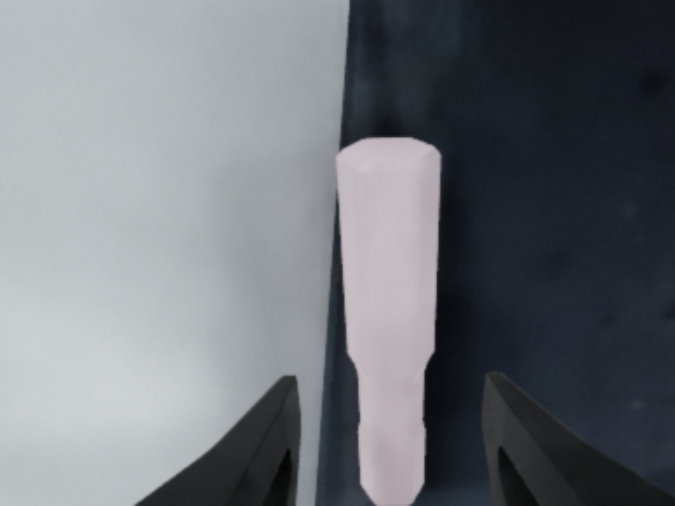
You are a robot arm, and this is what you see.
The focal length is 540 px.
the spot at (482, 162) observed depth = 12.9 centimetres.
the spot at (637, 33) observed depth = 11.4 centimetres.
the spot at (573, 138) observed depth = 12.5 centimetres.
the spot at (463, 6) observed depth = 11.4 centimetres.
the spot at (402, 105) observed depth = 12.4 centimetres.
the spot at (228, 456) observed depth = 7.7 centimetres.
